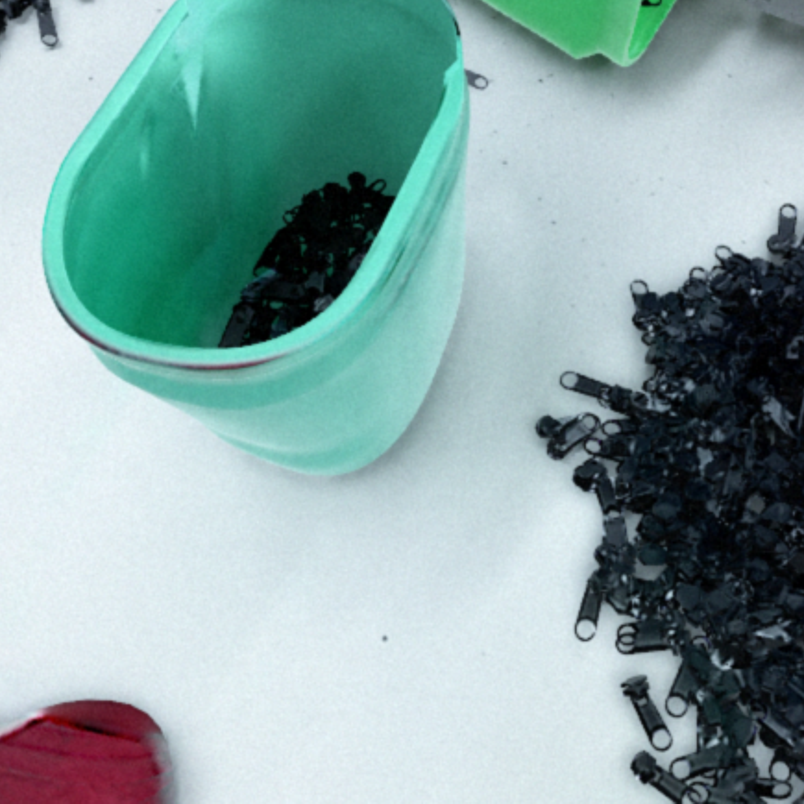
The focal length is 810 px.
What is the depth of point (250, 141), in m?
0.39
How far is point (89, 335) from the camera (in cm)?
24.6
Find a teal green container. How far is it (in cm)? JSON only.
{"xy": [337, 24], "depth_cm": 35.0}
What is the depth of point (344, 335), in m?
0.26
